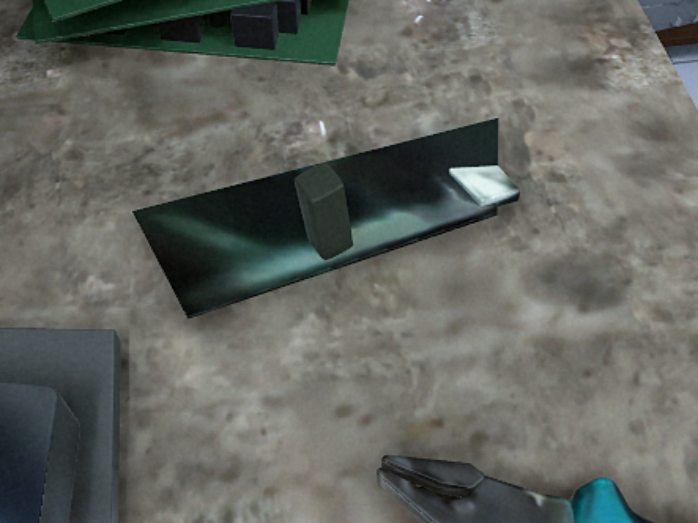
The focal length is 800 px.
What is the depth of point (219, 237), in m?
0.317
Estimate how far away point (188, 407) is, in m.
0.279
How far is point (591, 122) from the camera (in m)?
0.355
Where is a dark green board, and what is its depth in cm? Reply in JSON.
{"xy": [204, 230], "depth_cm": 32.0}
